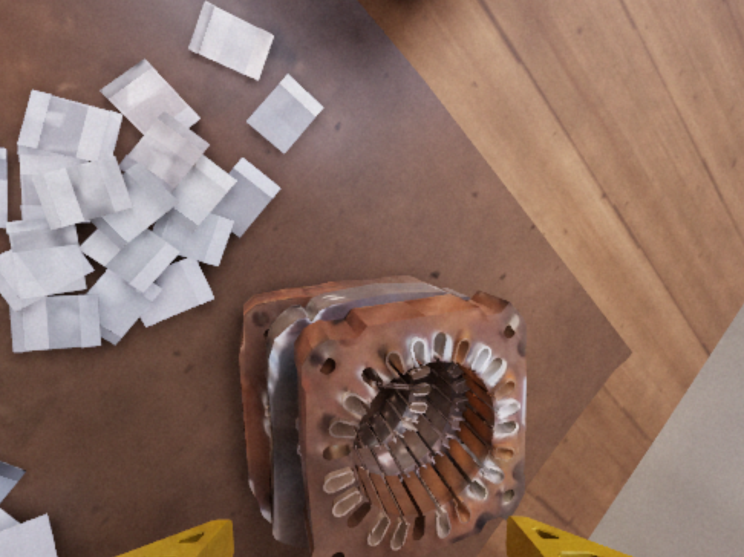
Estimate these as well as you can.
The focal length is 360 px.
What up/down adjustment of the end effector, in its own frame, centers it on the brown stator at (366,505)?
Down by 3.0 centimetres

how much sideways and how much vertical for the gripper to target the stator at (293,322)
Left by 3.7 centimetres and up by 5.0 centimetres

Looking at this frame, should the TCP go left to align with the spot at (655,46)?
No

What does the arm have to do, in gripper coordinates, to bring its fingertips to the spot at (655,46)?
Right by 23.6 centimetres, up by 23.3 centimetres and forward by 21.3 centimetres

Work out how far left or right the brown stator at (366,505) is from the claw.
Left by 0.3 centimetres

